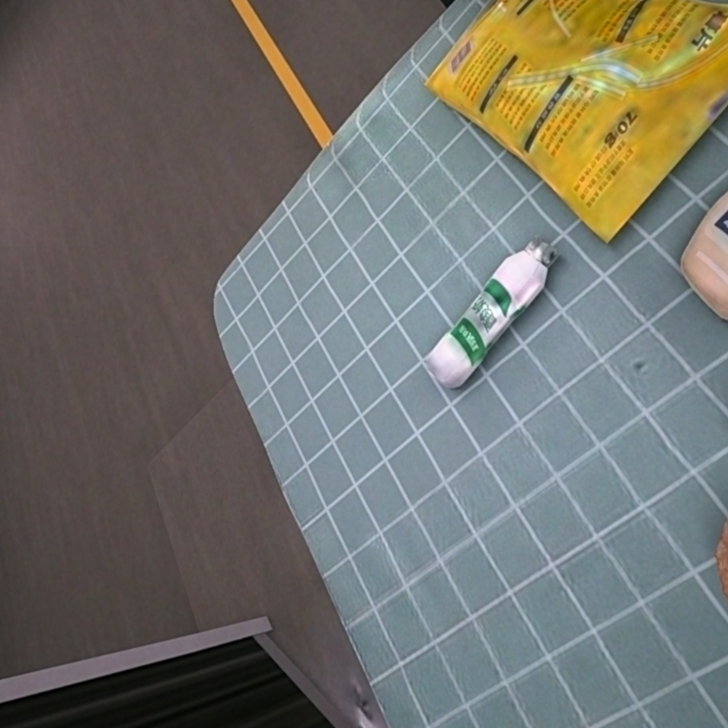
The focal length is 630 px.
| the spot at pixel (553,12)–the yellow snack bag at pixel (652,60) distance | 4 inches |
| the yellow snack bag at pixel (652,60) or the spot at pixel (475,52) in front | The yellow snack bag at pixel (652,60) |
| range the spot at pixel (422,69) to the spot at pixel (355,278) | 8 inches |
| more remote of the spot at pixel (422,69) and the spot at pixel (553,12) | The spot at pixel (422,69) |
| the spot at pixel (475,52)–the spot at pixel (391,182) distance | 5 inches |
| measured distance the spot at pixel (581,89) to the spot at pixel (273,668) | 54 inches |
